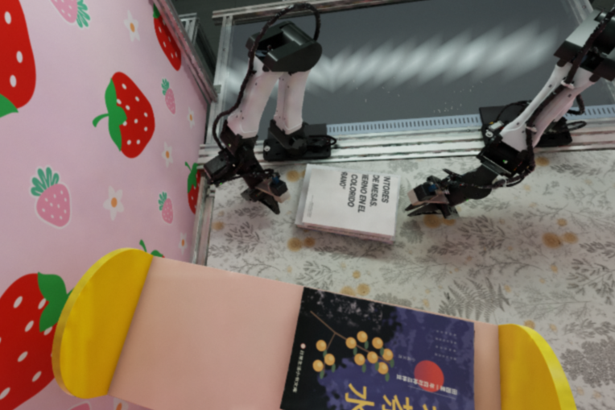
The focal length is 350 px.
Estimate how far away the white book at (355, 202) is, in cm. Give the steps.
Real size ≈ 21.7 cm
Edge pixels: (307, 195), (395, 208)
Size in the image = √((395 − 307)² + (208 − 195)²) = 89 px
Distance = focal length × real size / size in the image = 350 × 21.7 / 89 = 85.3 cm
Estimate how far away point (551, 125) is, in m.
0.78
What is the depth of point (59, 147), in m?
0.53
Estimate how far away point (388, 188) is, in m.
0.87
